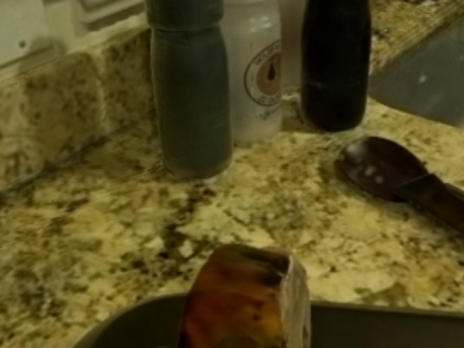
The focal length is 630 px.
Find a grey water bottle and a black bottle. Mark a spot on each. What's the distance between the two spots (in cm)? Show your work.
Grey water bottle: at (189, 119), depth ≈ 58.1 cm
Black bottle: at (321, 42), depth ≈ 63.2 cm
Difference across the image ≈ 15.1 cm
Depth difference = 63.2 - 58.1 = 5.1 cm
Straight-line distance = √(difference across the image² + depth difference²) = √(15.1² + 5.1²) = 15.9 cm
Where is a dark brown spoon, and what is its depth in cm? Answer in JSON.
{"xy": [387, 171], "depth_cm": 60.0}
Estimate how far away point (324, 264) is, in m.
0.506
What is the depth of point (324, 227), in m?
0.546
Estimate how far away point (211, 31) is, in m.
0.555
